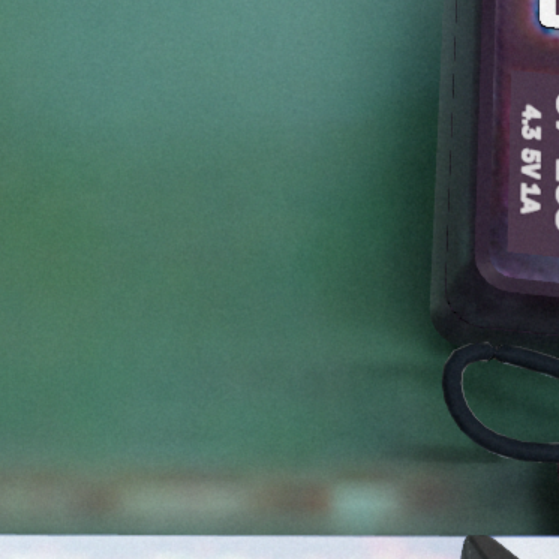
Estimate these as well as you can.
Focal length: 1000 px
shallower of the spot at pixel 327,77 and the spot at pixel 555,297 - The spot at pixel 555,297.
shallower of the spot at pixel 213,243 and the spot at pixel 514,195 - The spot at pixel 514,195.
shallower of the spot at pixel 484,257 and the spot at pixel 387,185 - The spot at pixel 484,257.
